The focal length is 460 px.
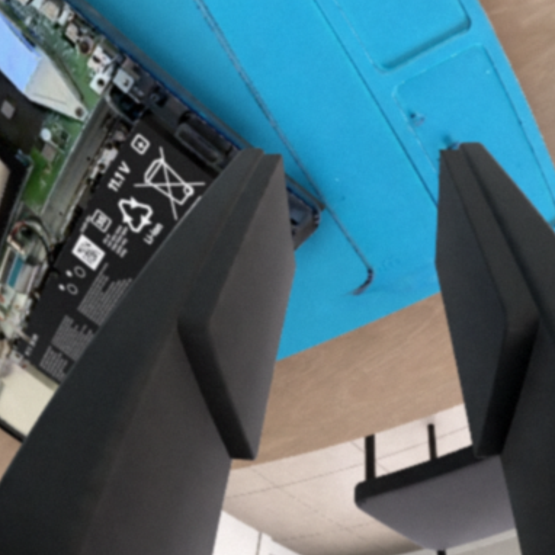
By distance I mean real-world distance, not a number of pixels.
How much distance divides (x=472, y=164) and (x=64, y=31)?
17.4 cm

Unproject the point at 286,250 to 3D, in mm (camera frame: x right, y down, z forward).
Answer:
(2, -4, 76)

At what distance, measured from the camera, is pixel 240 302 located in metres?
0.049

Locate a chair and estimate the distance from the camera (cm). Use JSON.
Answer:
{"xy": [436, 506], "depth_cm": 86.9}

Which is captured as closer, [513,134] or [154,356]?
[154,356]

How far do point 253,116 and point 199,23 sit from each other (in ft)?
0.145

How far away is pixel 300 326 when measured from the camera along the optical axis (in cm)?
23.9

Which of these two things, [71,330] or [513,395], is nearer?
[513,395]

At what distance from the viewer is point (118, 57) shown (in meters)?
0.161

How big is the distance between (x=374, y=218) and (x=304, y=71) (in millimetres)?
70

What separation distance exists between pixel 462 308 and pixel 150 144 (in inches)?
6.16

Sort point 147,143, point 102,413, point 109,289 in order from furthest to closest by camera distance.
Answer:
point 109,289 → point 147,143 → point 102,413

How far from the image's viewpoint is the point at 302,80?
0.167m

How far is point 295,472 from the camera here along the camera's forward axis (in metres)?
1.684

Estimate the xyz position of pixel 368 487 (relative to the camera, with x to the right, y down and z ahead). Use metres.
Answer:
(0.168, 0.445, 0.889)

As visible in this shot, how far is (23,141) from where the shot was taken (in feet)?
0.621

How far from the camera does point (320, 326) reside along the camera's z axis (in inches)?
9.32

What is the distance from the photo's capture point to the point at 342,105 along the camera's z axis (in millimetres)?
170
